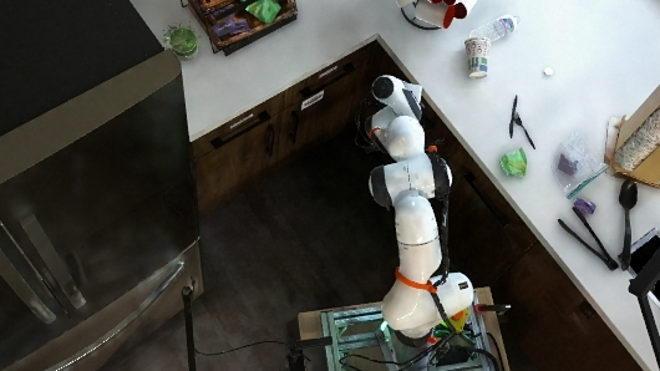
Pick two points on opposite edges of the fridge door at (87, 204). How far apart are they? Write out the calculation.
Physical size ≈ 45.8 cm
Endpoints: (11, 245), (190, 151)
Apparent size = √((190 − 11)² + (245 − 151)²) = 202 px
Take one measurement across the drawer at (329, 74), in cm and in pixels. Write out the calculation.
Physical size ≈ 34.7 cm
Endpoints: (282, 101), (364, 55)
Apparent size = √((364 − 282)² + (101 − 55)²) = 94 px
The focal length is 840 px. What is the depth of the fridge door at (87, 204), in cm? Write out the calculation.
Distance = focal length × physical size / apparent size = 840 × 45.8 / 202 = 190.5 cm
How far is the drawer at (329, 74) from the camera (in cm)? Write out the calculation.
Distance = focal length × physical size / apparent size = 840 × 34.7 / 94 = 310.1 cm
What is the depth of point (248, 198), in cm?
347.6
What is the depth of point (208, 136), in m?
2.72
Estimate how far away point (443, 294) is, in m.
2.20
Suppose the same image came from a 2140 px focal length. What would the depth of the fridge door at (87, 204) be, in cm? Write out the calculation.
Distance = focal length × physical size / apparent size = 2140 × 45.8 / 202 = 485.2 cm
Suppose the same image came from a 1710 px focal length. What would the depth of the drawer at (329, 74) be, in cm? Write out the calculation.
Distance = focal length × physical size / apparent size = 1710 × 34.7 / 94 = 631.2 cm
